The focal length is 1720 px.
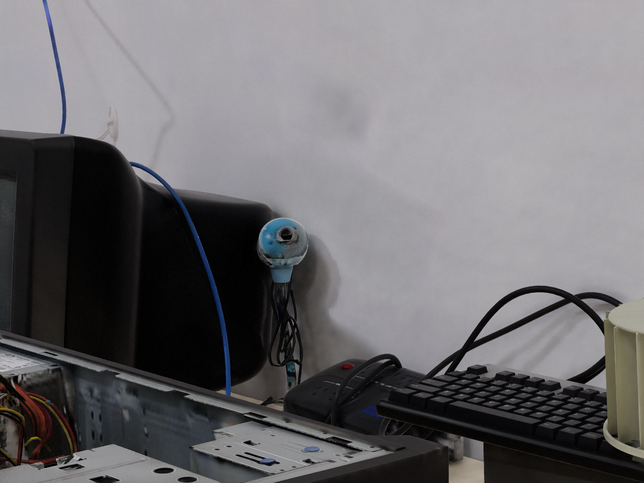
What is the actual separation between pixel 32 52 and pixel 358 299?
30.50 inches

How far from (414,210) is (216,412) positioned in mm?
513

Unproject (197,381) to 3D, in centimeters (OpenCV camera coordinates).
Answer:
(-14.7, 16.4, 202.1)

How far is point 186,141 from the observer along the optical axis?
224.7 cm

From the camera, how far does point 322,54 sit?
201.1cm

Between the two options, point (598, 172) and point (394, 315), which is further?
point (394, 315)

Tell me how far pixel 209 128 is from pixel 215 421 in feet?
2.568

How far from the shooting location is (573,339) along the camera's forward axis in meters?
1.755

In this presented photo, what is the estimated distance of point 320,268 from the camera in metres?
2.062

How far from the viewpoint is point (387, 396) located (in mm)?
1859

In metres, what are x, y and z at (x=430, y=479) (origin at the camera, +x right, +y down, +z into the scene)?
(0.083, 0.180, 1.303)

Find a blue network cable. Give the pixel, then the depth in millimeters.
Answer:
(167, 186), 2000 millimeters

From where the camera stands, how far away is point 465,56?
1.828 meters

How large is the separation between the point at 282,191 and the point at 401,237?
0.716 feet

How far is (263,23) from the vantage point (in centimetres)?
209.1

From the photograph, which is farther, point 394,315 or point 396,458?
point 394,315

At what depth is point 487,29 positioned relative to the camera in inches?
70.80

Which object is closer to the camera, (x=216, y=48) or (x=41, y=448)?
(x=41, y=448)
